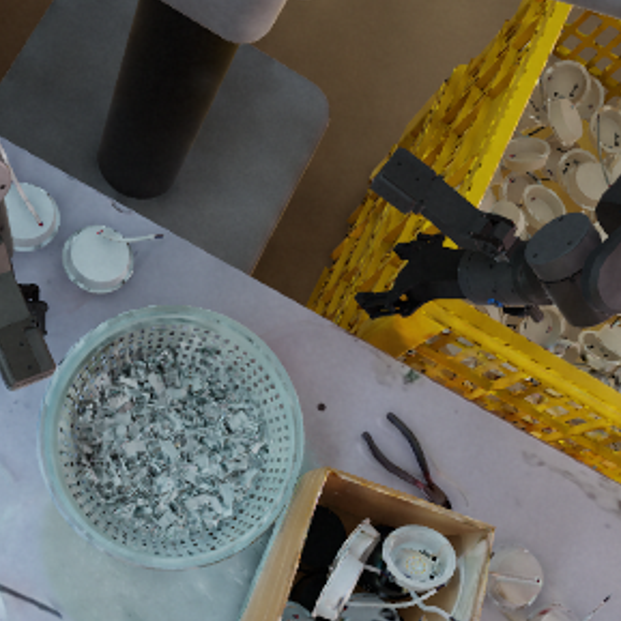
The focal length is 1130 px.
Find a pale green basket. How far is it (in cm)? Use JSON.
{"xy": [84, 523], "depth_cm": 105.3}
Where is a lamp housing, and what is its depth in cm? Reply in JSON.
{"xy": [508, 564], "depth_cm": 125.8}
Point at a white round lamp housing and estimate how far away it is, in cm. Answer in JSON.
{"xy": [87, 263], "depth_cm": 116.6}
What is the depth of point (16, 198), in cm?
115.4
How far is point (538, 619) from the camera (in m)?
1.264
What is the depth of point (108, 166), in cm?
171.9
